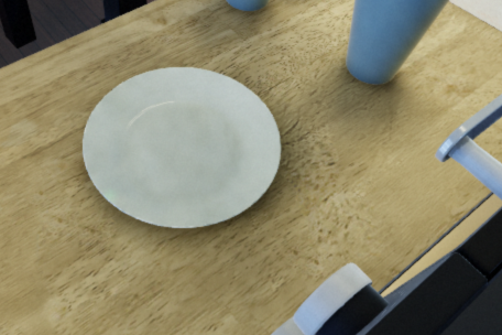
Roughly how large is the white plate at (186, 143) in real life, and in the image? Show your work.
True size ≈ 17.1 cm
Edge pixels: (82, 147), (280, 147)
Apparent size = 280 − 82 = 198 px
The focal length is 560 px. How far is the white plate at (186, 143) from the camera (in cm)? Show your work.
Depth = focal length × true size / apparent size = 560 × 17.1 / 198 = 48.4 cm
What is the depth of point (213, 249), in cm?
44.9
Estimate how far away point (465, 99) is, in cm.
57.0
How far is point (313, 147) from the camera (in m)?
0.519
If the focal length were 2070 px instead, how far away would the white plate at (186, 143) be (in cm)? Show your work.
Depth = focal length × true size / apparent size = 2070 × 17.1 / 198 = 178.8 cm
